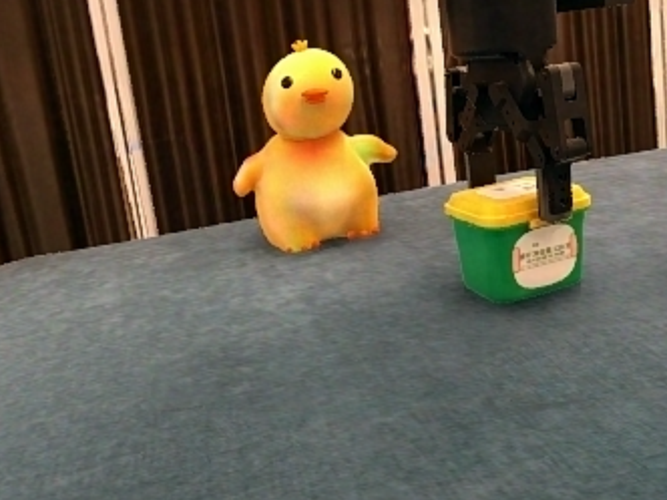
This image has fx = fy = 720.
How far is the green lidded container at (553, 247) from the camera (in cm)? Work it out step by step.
Actual size ≈ 8.7 cm
Edges: (460, 260), (582, 251)
Size in pixels = √((582 − 460)² + (260 − 251)²) = 122 px
Distance from the camera = focal length × actual size ÷ size in pixels = 720 × 8.7 ÷ 122 = 51.3 cm
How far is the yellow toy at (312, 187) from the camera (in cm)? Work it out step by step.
Actual size ≈ 18.3 cm
Edges: (292, 250), (349, 72)
Size in pixels = √((349 − 292)² + (250 − 72)²) = 187 px
Distance from the camera = focal length × actual size ÷ size in pixels = 720 × 18.3 ÷ 187 = 70.5 cm
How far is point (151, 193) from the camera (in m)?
1.260
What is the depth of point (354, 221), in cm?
72.1
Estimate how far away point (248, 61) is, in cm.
118.0
